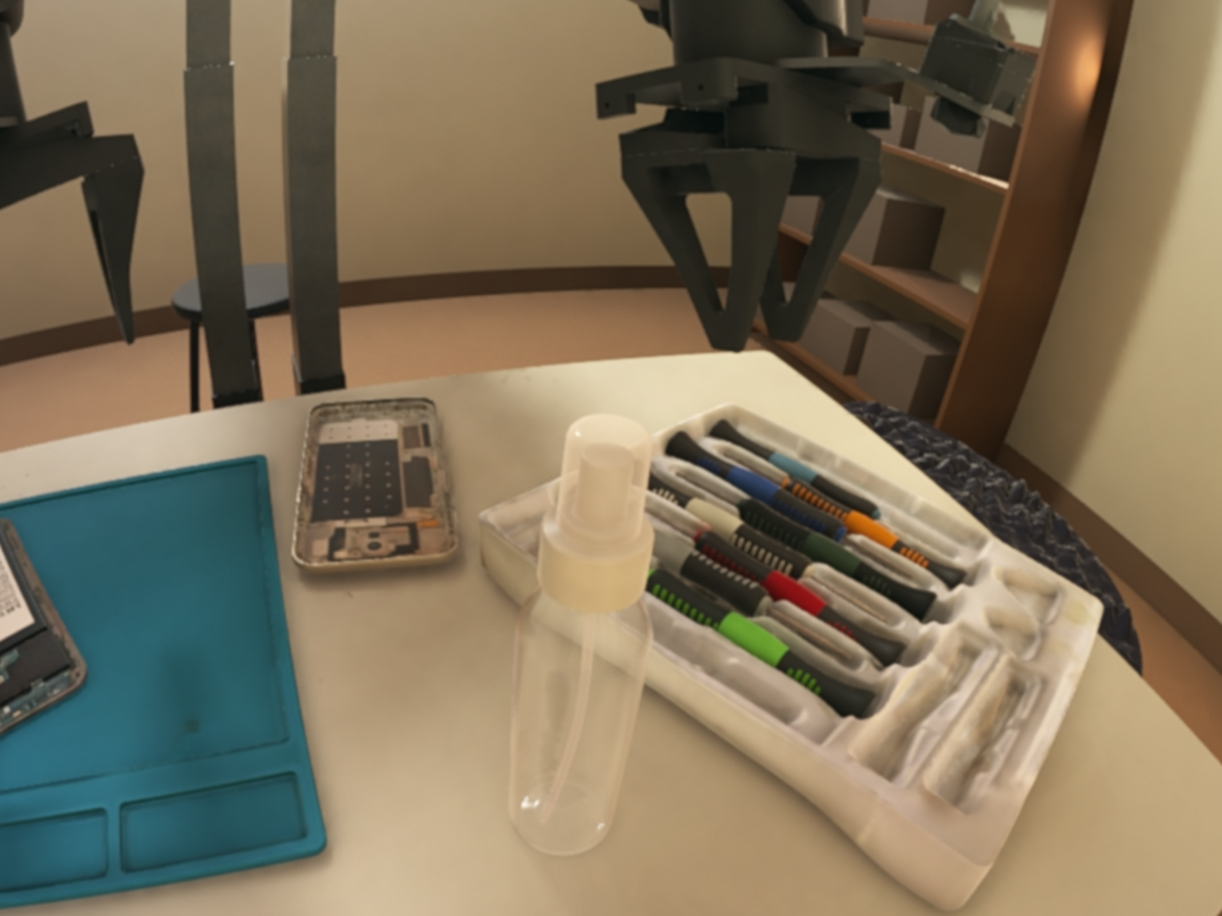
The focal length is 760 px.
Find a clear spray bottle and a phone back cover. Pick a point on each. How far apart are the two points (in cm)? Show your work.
Clear spray bottle: at (587, 605), depth ~ 15.5 cm
Phone back cover: at (368, 497), depth ~ 34.3 cm
Gap in the image plane ~ 10.9 cm
Depth gap = 34.3 - 15.5 = 18.8 cm
Straight-line distance = sqrt(gap in the image plane**2 + depth gap**2) = sqrt(10.9**2 + 18.8**2) = 21.7 cm
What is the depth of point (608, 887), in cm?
20.6
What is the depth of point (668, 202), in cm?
25.6
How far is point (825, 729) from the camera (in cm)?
24.1
